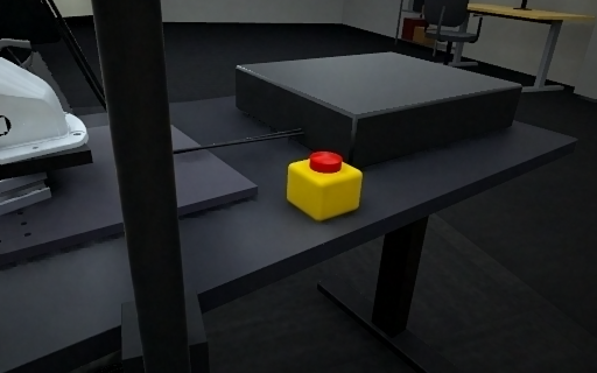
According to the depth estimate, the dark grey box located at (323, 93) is 73.0 cm from the camera.
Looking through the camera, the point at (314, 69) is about 89.2 cm away.
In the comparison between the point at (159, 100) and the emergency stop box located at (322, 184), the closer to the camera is the point at (159, 100).
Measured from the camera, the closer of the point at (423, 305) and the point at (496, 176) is the point at (496, 176).
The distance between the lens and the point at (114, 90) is 22.1 cm.
